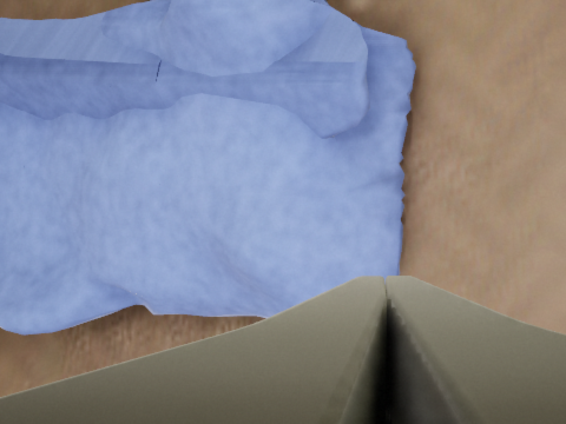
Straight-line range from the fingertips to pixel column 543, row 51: 10.6 centimeters.
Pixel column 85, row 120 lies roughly 13.9 centimeters from the fingertips.
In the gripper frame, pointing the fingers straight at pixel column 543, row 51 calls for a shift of 3.5 centimeters right and 1.1 centimeters up.
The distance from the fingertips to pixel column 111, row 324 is 15.6 centimeters.
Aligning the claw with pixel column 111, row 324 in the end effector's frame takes 7.4 centimeters left and 6.7 centimeters down.
